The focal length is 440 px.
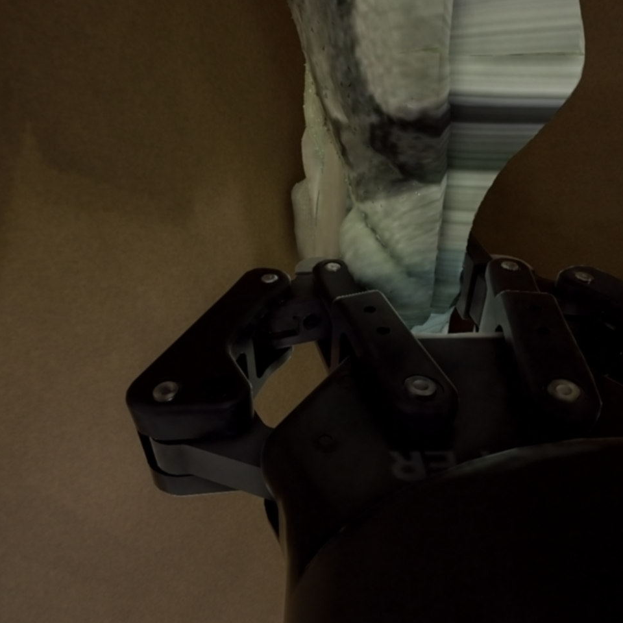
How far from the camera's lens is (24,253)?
0.135m

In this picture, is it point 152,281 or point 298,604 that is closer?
point 298,604

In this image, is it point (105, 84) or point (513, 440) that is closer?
point (513, 440)

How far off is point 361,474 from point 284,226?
0.152 metres

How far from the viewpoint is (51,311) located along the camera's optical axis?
5.62 inches

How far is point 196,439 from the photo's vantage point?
85mm

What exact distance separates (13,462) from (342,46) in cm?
15.7

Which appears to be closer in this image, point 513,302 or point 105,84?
point 513,302

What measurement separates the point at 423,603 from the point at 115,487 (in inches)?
6.29

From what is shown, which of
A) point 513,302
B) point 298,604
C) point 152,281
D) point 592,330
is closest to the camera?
point 298,604

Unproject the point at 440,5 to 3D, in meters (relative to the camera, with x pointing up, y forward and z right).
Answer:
(0.055, 0.078, 0.023)

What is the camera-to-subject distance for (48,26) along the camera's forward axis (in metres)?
0.130

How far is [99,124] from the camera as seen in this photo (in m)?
0.142

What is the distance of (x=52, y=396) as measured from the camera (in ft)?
0.484

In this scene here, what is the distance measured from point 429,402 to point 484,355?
29mm

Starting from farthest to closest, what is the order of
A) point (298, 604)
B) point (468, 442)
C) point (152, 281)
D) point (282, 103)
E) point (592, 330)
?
point (282, 103) → point (152, 281) → point (592, 330) → point (468, 442) → point (298, 604)

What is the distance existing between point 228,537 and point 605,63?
336 millimetres

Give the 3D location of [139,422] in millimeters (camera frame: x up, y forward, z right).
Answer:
(-21, 82, -33)

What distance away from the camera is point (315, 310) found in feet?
0.406

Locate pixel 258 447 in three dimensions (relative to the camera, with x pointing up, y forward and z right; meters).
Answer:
(-0.026, 0.083, -0.010)

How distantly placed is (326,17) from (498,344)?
78 mm

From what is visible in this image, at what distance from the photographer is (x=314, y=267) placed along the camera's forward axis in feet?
0.415

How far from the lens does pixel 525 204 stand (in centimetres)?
32.5
